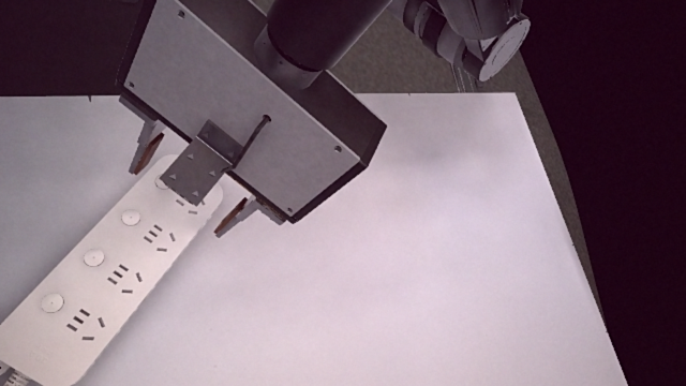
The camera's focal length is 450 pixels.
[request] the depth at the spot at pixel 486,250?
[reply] 0.577 metres
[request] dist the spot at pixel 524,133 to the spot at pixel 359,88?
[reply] 0.811 metres
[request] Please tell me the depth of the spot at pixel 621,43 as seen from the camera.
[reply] 1.556 metres
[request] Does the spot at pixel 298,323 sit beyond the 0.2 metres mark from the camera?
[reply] yes
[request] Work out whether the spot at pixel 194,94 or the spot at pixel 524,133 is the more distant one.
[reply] the spot at pixel 524,133
